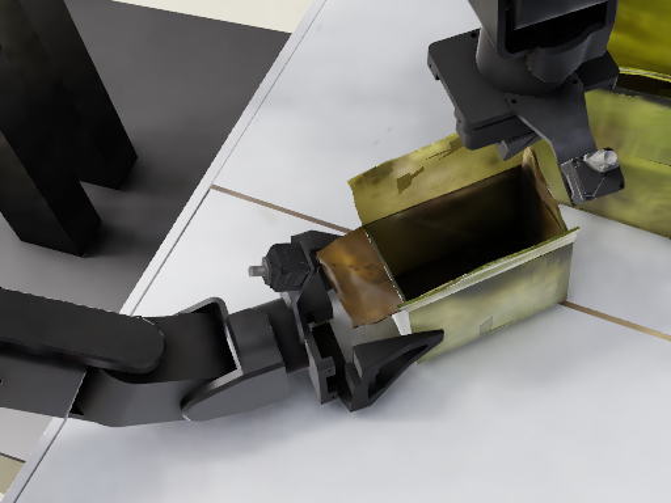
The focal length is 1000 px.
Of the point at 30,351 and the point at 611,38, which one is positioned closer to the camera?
the point at 30,351

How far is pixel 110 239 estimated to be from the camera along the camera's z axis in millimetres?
1121

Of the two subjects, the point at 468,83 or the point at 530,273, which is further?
the point at 530,273

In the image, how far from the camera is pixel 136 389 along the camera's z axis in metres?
0.687

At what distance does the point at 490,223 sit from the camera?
2.660 feet

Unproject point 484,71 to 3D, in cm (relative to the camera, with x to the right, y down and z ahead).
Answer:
(8.9, -10.8, 60.0)

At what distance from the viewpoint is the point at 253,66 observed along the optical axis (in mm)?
1234

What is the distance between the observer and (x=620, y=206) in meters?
0.809

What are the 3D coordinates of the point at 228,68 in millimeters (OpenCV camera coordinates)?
(-132, -226, 1237)

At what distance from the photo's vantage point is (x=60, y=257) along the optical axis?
111.6cm

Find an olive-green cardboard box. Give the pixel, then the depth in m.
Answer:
(450,210), 0.775 m

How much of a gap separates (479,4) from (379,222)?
236 mm

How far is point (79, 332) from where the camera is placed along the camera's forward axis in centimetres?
67.6

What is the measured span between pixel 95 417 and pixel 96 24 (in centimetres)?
74.0

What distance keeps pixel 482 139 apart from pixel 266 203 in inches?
12.42

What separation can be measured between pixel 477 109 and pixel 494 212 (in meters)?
0.218

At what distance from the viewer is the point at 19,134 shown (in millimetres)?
953

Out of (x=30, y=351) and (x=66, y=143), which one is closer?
(x=30, y=351)
